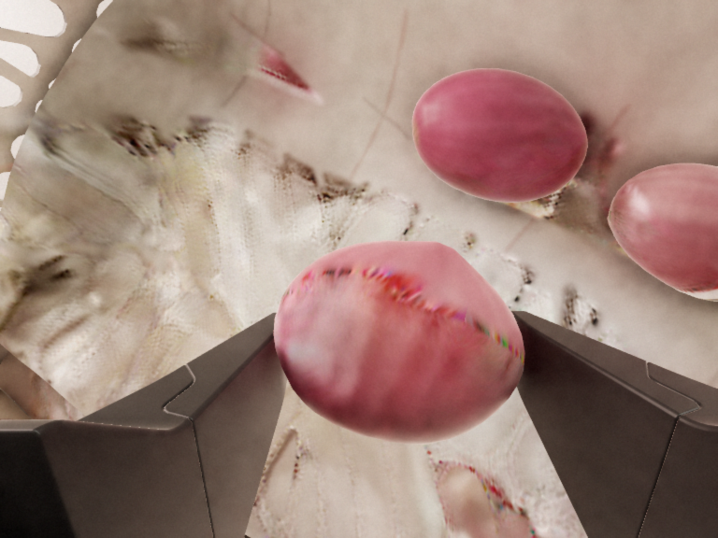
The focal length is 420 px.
I need the actual distance from the spot at (388, 261) to the onion at pixel (434, 317), not the on-screen one.
1.4 cm
Need depth of the onion at pixel (434, 317) from the camera.
7.3 cm
Compute the depth of the spot at (470, 164) in camera coordinates.
13.8 cm
i need the depth for the spot at (235, 284)
19.3 cm
Which one is closer to the lens, the spot at (566, 510) or the spot at (388, 261), in this image?
the spot at (388, 261)
